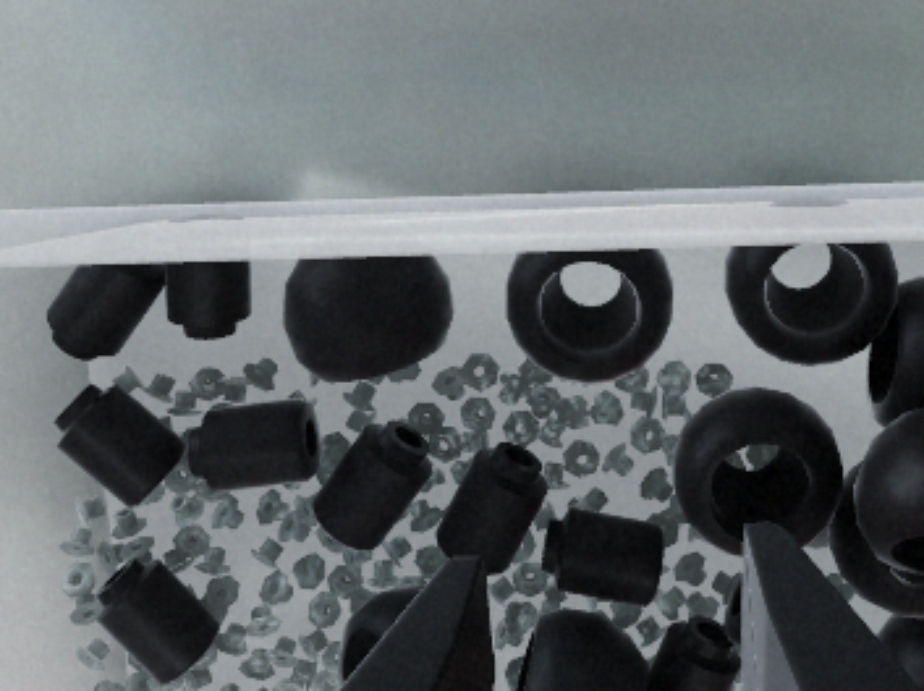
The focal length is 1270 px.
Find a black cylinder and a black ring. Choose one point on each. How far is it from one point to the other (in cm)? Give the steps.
Black cylinder: pixel (511, 488), depth ≈ 13.4 cm
Black ring: pixel (569, 357), depth ≈ 13.1 cm
Difference across the image ≈ 1.6 cm
Depth difference = 13.4 - 13.1 = 0.3 cm
Straight-line distance = √(difference across the image² + depth difference²) = √(1.6² + 0.3²) = 1.6 cm
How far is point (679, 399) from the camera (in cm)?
14.2
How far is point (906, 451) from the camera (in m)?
0.119
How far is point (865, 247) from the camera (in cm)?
12.7
